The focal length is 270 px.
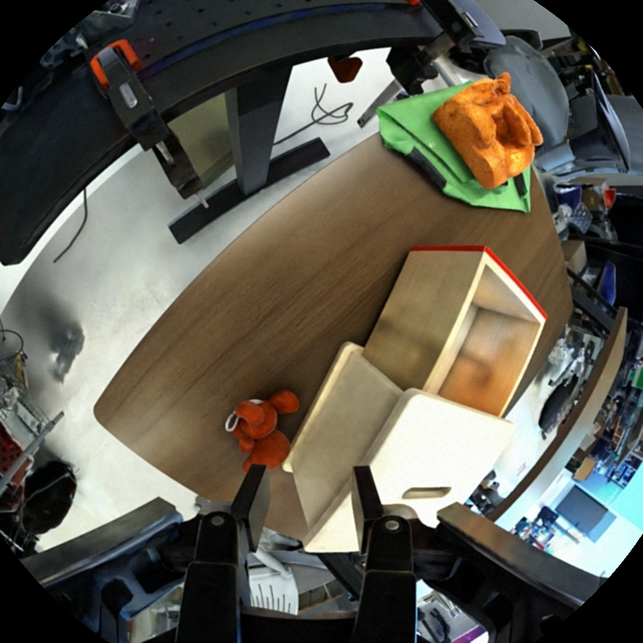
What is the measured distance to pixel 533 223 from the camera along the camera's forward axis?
27.8cm

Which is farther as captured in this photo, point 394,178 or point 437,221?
point 437,221

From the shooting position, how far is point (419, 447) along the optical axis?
0.14m

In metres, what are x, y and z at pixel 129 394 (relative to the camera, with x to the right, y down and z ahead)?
(-0.178, 0.067, 0.195)

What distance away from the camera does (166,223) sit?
2.507 feet

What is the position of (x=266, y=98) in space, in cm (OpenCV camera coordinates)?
(-7.4, -29.9, 26.4)

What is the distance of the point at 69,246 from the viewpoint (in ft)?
2.14

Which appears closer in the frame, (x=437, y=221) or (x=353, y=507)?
(x=353, y=507)

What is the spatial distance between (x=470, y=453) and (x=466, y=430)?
0.03 meters

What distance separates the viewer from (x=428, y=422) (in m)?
0.14

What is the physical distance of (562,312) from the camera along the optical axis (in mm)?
345

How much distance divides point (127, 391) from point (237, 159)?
509 millimetres

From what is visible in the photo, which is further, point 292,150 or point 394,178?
point 292,150

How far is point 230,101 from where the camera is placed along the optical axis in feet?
0.84

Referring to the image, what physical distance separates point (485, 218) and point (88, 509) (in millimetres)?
2124

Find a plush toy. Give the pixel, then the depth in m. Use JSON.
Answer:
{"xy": [266, 448], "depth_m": 0.203}

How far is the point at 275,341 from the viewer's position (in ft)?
0.73

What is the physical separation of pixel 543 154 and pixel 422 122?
738 mm
